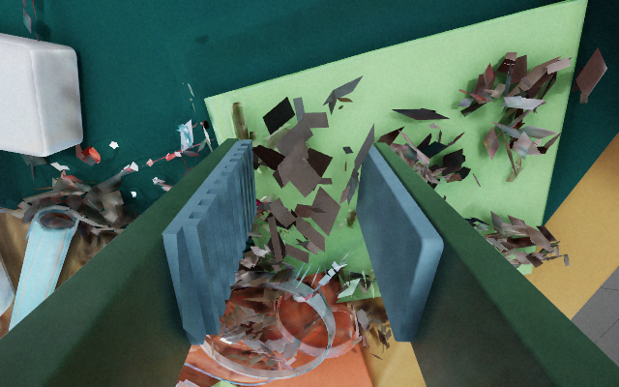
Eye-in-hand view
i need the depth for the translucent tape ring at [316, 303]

5.9 inches.

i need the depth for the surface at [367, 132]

4.6 inches.

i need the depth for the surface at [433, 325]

1.6 inches.

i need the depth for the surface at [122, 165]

5.0 inches.

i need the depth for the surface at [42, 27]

4.0 inches.

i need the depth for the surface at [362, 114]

4.5 inches.

